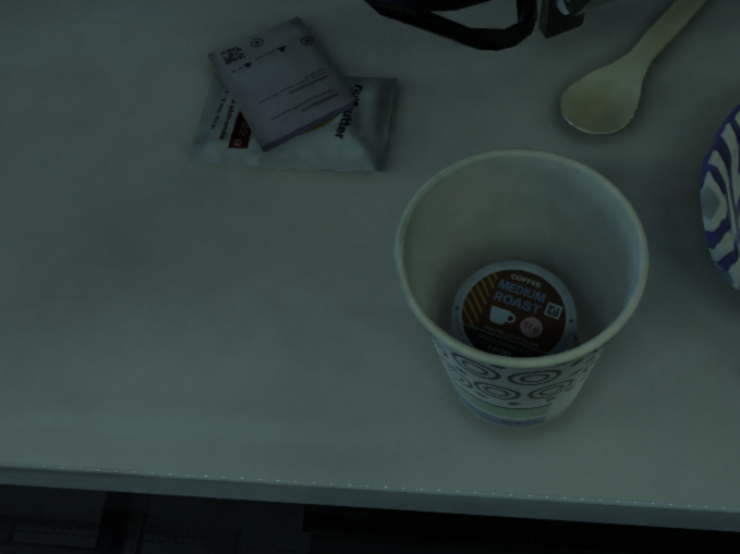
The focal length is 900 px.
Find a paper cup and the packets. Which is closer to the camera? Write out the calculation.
Paper cup: at (560, 234), depth ≈ 37.1 cm
Packets: at (230, 134), depth ≈ 49.9 cm
Depths: 37.1 < 49.9
Closer: paper cup
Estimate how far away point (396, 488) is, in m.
0.40
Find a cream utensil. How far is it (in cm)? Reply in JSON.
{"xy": [615, 98], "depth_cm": 47.6}
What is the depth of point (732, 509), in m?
0.38
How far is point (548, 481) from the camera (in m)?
0.39
